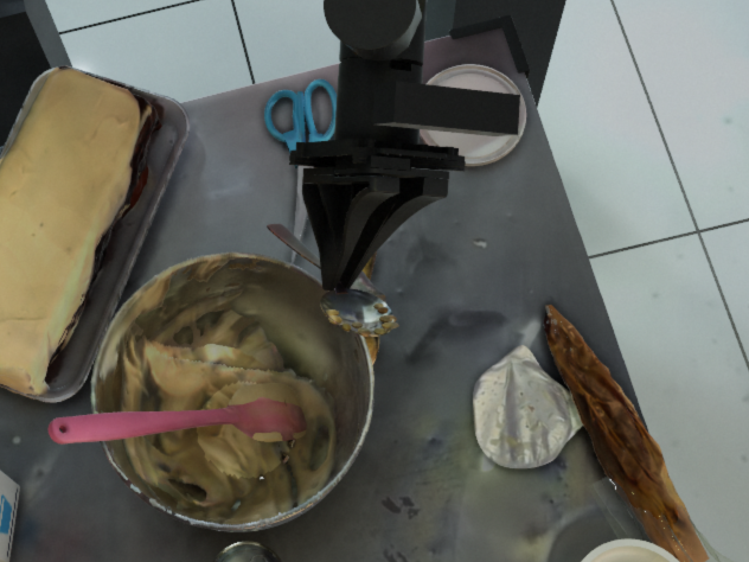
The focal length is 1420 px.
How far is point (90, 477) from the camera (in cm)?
129.2
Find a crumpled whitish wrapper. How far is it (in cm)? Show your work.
Pixel: (530, 422)
Opposite edges: (481, 375), (558, 454)
Apparent size = √((558 - 481)² + (454 - 375)²) = 110 px
Real size ≈ 9.5 cm
Distance = focal length × real size / apparent size = 1420 × 9.5 / 110 = 122.6 cm
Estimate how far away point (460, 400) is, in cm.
127.8
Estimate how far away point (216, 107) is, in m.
1.408
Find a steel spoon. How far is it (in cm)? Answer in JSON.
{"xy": [339, 307], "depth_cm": 98.4}
